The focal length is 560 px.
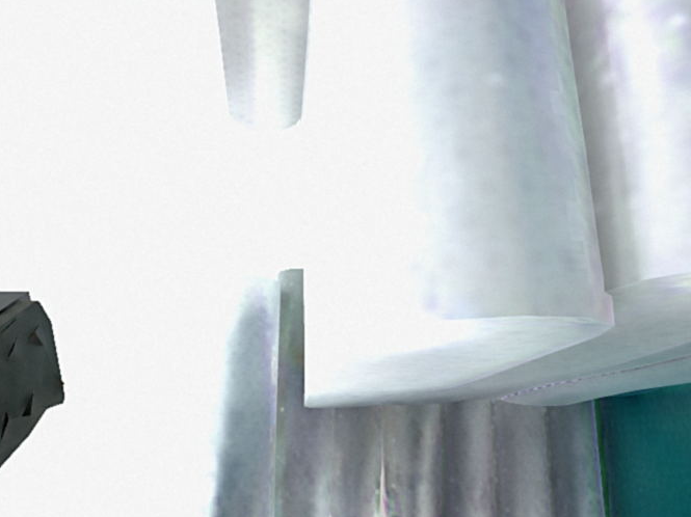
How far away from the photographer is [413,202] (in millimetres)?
96

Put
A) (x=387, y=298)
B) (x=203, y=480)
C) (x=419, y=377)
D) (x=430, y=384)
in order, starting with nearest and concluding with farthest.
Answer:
1. (x=387, y=298)
2. (x=419, y=377)
3. (x=430, y=384)
4. (x=203, y=480)

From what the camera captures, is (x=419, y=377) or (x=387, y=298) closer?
(x=387, y=298)

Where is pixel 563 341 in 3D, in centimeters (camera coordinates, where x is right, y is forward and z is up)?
(4.4, 11.2, -1.7)

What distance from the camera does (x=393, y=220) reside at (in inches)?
3.83

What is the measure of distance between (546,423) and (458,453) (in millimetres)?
68

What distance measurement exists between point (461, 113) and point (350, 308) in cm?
3.9

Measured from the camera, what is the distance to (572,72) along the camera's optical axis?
4.43 inches

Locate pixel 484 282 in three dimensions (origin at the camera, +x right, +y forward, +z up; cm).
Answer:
(2.2, 8.9, -0.4)

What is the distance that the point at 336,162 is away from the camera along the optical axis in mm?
117

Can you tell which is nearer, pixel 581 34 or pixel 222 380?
pixel 581 34

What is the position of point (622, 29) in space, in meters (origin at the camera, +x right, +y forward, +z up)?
(0.052, 0.106, 0.043)

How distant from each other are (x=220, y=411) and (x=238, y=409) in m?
0.011

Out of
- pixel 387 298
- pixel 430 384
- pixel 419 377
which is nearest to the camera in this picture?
pixel 387 298

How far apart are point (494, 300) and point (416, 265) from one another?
0.045 ft

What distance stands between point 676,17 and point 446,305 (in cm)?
6.7

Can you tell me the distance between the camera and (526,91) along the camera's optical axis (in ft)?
0.329

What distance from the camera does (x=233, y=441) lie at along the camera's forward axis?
0.340 m

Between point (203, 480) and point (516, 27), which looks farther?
point (203, 480)

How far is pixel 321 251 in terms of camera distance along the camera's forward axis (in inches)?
5.49

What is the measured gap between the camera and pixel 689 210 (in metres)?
0.090

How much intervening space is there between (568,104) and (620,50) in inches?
0.54

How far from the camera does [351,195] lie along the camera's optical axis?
0.351ft
